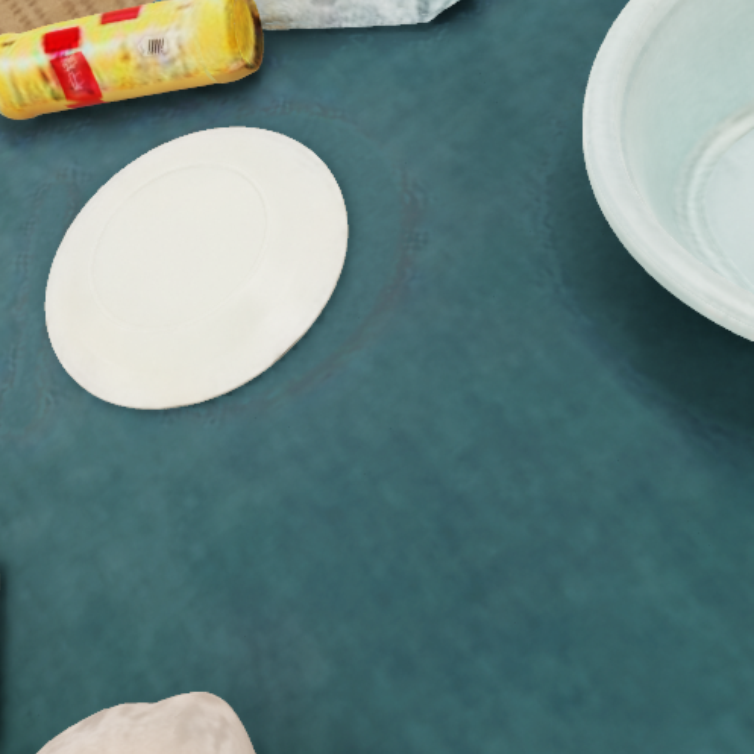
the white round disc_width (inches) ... 8.0
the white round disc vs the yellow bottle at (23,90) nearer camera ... white round disc
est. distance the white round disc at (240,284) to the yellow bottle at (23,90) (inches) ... 9.9
